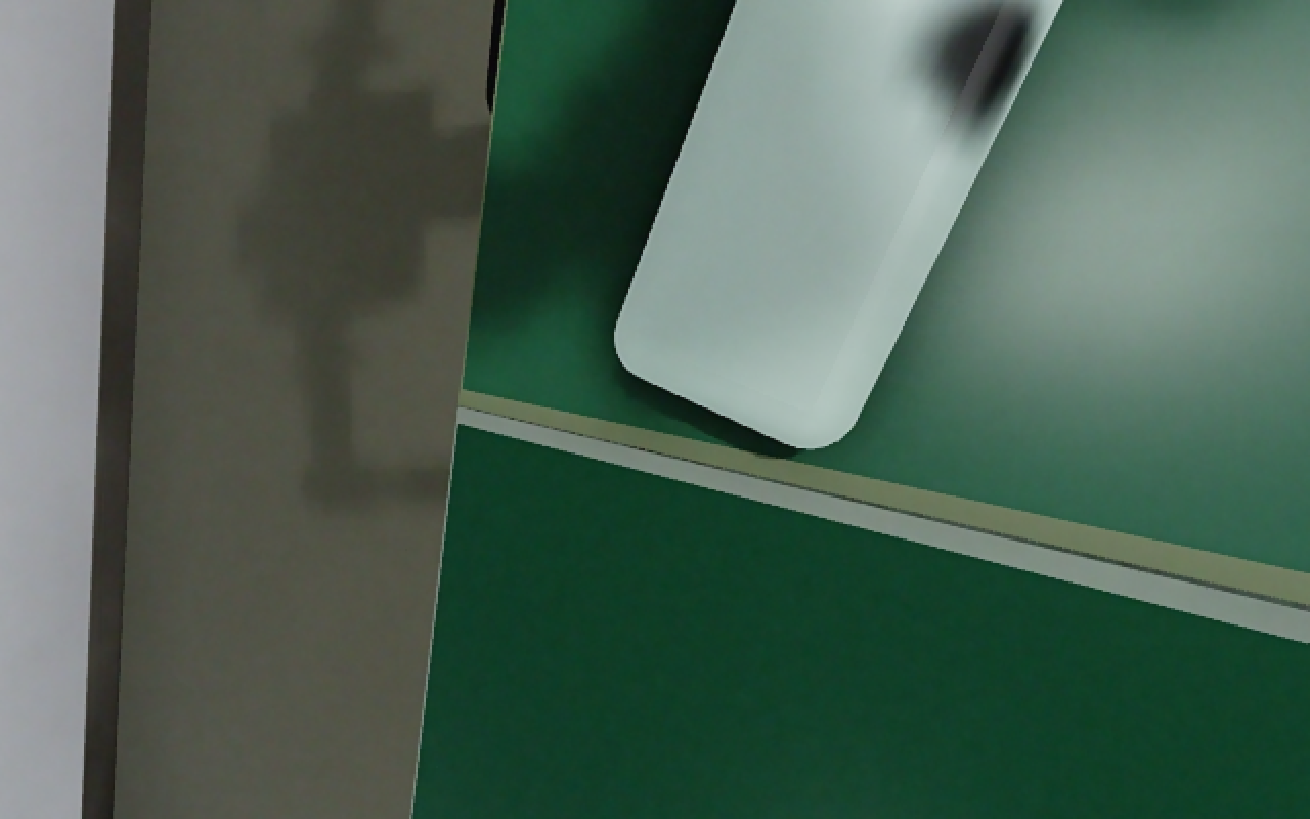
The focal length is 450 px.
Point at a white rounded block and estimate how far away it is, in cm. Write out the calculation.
Pixel: (832, 125)
Opposite edges: (694, 112), (947, 236)
Size in pixels = sqrt((947 - 694)^2 + (236 - 112)^2) = 282 px
Physical size ≈ 6.9 cm
Depth = focal length * physical size / size in pixels = 450 * 6.9 / 282 = 11.0 cm
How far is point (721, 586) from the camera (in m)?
0.149
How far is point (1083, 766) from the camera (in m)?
0.115
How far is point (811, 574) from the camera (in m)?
0.139
